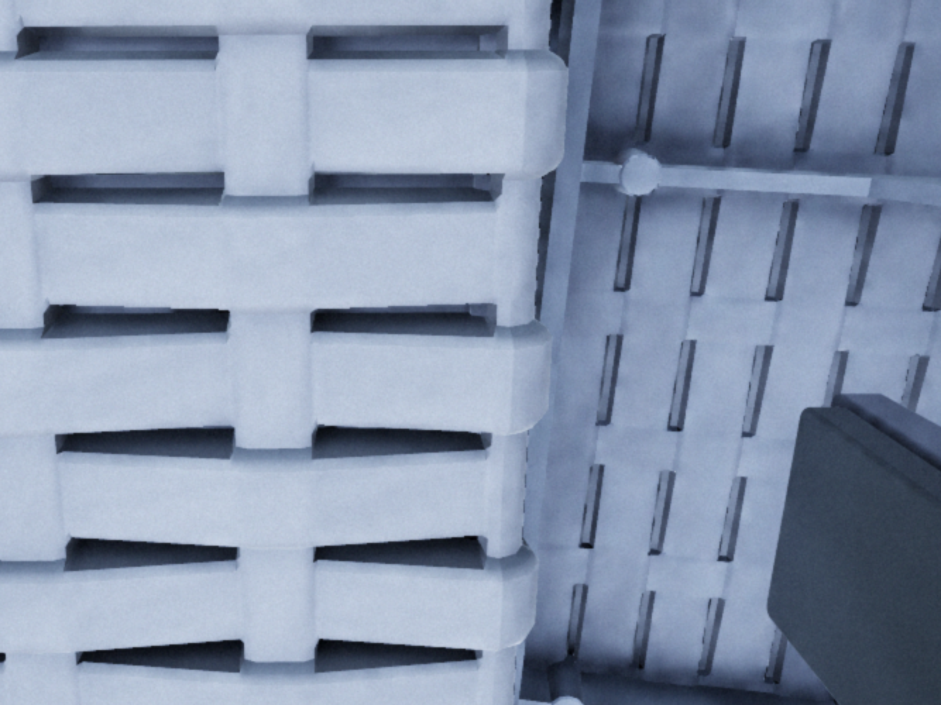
pixel x=902, y=251 L/R of the jaws: Right
pixel x=693, y=480 left or right of hand: Right
pixel x=902, y=251 approach-axis distance ahead of gripper: 1.9 inches
pixel x=693, y=480 ahead of fingertips along the gripper's axis: 1.9 inches
